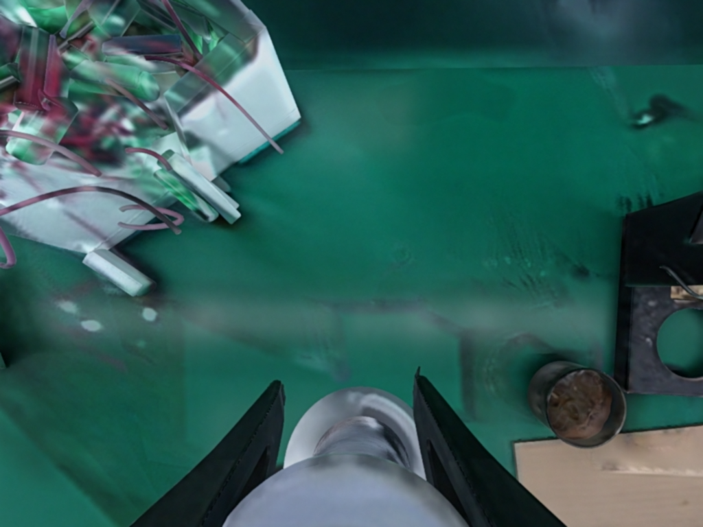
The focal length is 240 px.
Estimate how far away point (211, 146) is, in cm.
20.3
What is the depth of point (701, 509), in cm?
20.9
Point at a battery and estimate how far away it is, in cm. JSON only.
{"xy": [112, 270], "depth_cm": 21.4}
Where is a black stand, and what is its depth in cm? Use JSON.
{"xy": [677, 256], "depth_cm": 18.0}
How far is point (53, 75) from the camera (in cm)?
15.1
